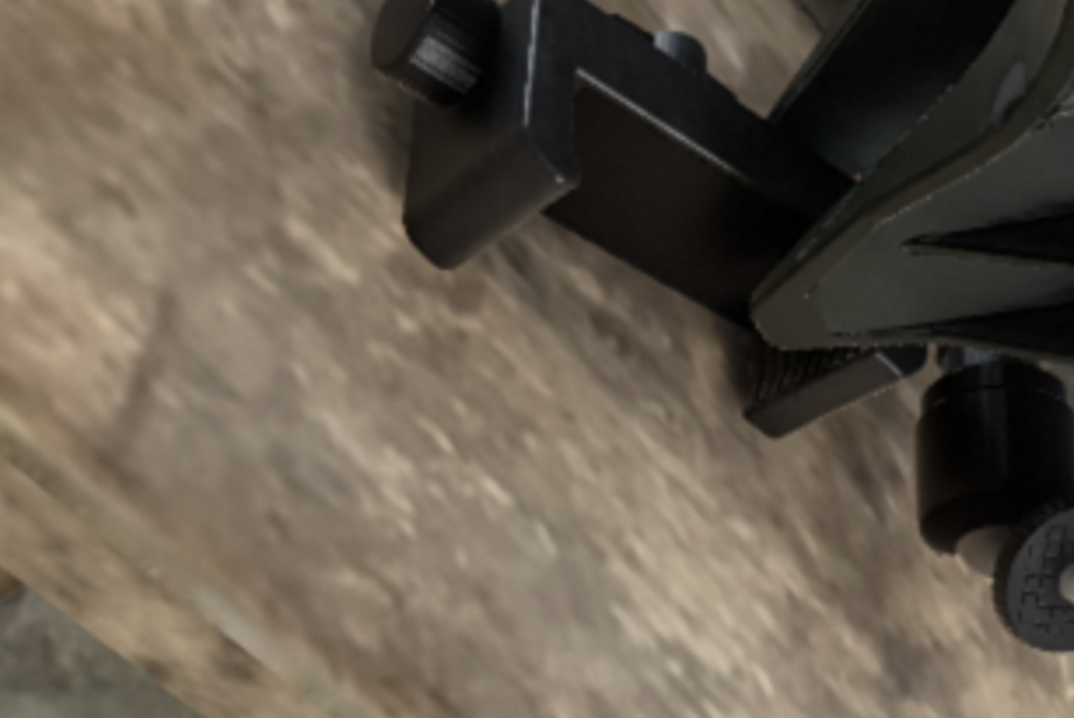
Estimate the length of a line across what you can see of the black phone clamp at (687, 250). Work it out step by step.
Real size ~ 9.4 cm
Endpoints: (371, 40), (888, 384)
Size in the image = sqrt((888 - 371)**2 + (384 - 40)**2) = 621 px
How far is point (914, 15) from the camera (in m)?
0.26
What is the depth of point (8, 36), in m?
0.22
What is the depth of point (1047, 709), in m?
0.34
